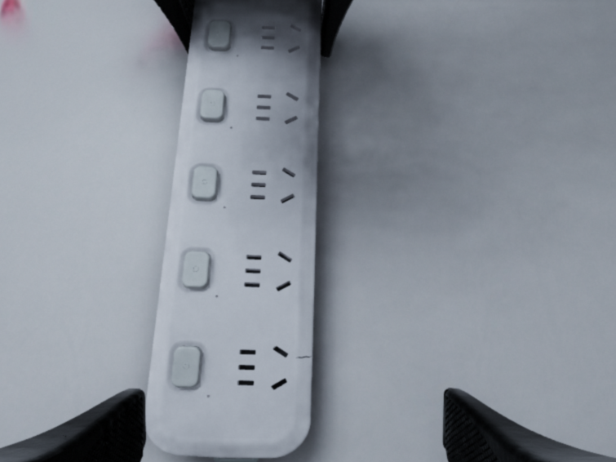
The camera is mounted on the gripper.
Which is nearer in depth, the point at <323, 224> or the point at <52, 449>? the point at <52, 449>
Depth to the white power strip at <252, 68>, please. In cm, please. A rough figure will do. 24 cm
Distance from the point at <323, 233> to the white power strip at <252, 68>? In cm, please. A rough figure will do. 9 cm
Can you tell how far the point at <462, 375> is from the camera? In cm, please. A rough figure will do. 23 cm
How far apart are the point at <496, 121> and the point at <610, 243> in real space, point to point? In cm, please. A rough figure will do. 9 cm
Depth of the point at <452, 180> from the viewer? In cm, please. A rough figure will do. 26 cm
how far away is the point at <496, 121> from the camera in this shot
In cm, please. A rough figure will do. 27 cm
